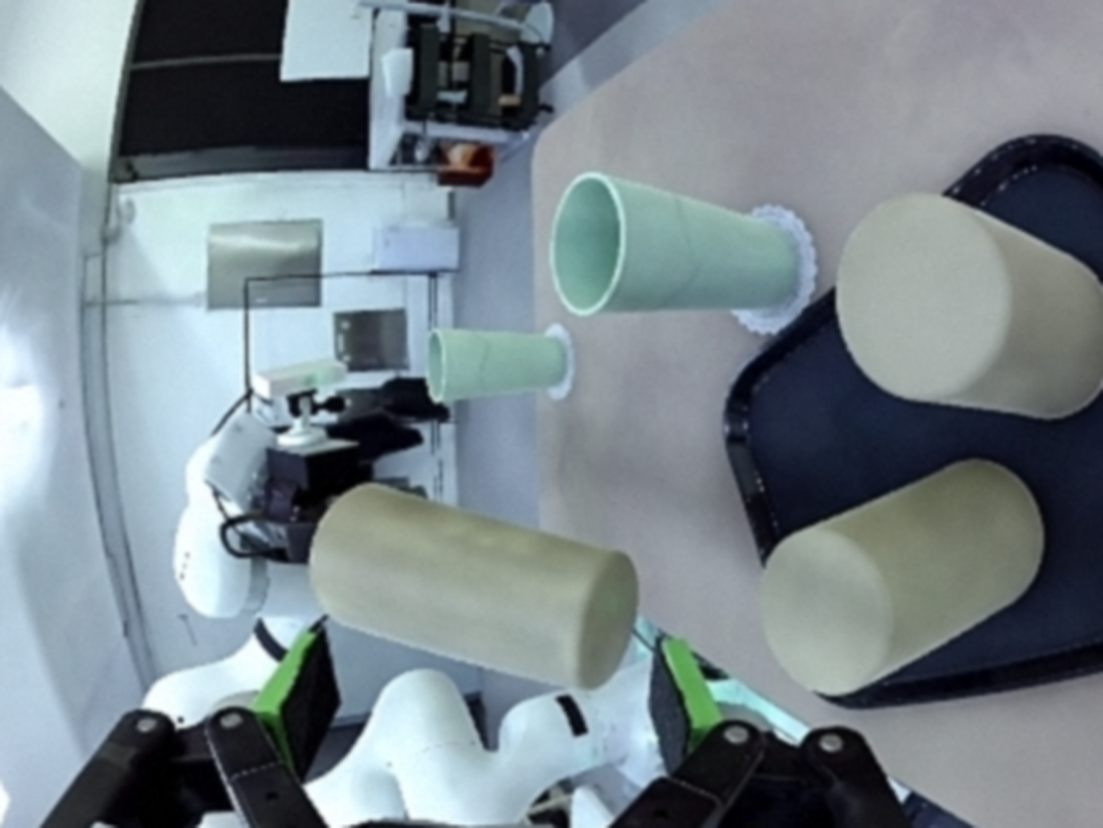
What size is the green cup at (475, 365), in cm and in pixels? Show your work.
Actual size ≈ 17.4 cm
Edge pixels: (426, 365), (566, 365)
Size in pixels = 566 − 426 = 140 px
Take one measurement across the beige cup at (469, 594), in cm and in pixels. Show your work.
Actual size ≈ 7.1 cm
Edge pixels: (453, 657), (491, 517)
Size in pixels = √((491 − 453)² + (657 − 517)²) = 145 px
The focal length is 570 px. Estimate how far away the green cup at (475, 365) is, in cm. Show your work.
Depth = focal length × actual size / size in pixels = 570 × 17.4 / 140 = 70.8 cm
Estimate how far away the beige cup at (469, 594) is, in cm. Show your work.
Depth = focal length × actual size / size in pixels = 570 × 7.1 / 145 = 27.9 cm
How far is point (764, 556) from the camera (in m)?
0.41
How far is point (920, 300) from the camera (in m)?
0.14
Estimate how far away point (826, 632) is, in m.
0.19
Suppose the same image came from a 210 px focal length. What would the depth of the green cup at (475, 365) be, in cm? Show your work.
Depth = focal length × actual size / size in pixels = 210 × 17.4 / 140 = 26.1 cm
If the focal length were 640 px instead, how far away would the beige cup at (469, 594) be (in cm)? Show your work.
Depth = focal length × actual size / size in pixels = 640 × 7.1 / 145 = 31.3 cm
